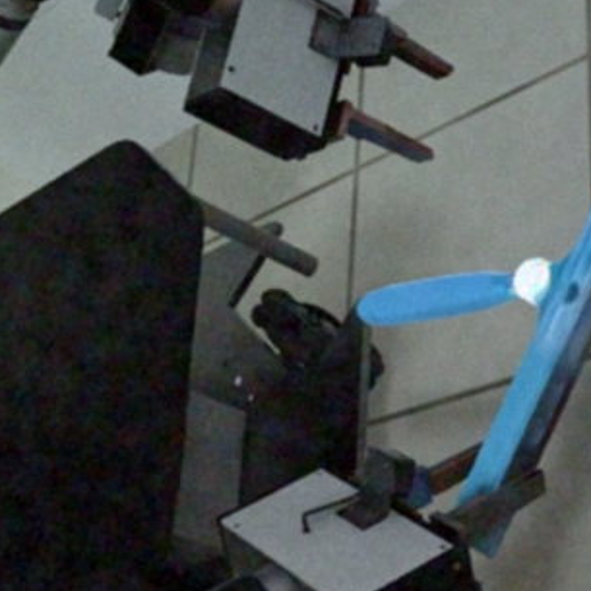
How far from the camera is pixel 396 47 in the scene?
3.087 ft

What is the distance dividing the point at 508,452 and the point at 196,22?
0.46 metres

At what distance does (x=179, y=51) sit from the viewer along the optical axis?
1.14m

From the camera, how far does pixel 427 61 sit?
95.0 cm

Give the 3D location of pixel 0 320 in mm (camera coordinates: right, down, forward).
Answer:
(-272, 23, 1273)

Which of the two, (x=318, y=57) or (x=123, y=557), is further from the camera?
(x=123, y=557)

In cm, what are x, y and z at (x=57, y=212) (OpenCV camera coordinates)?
(-21.9, -7.7, 126.6)

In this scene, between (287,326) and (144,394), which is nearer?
(144,394)

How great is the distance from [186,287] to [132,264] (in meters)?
0.09

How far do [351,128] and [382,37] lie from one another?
7.4 centimetres

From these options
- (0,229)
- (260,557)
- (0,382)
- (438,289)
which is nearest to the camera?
(260,557)

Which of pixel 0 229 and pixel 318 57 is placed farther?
pixel 0 229

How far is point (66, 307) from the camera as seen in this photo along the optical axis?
1.19m

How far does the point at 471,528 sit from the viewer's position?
32.77 inches

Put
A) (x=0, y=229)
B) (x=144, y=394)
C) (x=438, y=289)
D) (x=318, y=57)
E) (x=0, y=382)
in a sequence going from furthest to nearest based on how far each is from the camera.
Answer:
1. (x=0, y=229)
2. (x=0, y=382)
3. (x=144, y=394)
4. (x=438, y=289)
5. (x=318, y=57)

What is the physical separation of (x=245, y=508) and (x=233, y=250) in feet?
1.79

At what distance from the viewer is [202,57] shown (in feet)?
2.85

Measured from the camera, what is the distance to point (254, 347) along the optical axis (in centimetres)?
128.6

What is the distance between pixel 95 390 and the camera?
1.10 m

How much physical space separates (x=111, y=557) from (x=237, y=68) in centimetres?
37.8

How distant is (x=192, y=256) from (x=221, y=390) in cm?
26.2

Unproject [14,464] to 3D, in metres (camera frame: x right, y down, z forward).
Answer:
(-0.237, 0.142, 1.158)

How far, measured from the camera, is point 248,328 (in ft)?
4.28
